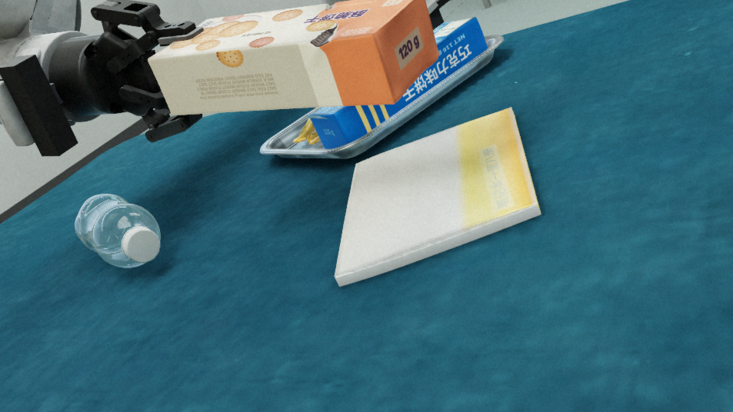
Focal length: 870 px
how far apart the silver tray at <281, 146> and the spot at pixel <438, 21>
about 48.8 centimeters

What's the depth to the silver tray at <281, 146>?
about 97.0 centimeters

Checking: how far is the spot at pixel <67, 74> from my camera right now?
about 79.7 centimeters

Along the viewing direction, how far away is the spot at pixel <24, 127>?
about 79.6 centimeters

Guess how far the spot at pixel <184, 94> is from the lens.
about 71.9 centimeters

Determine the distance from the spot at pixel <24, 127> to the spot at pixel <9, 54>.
about 10.0 centimeters

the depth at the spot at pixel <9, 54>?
about 84.9 centimeters

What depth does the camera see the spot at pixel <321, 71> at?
about 64.0 centimeters

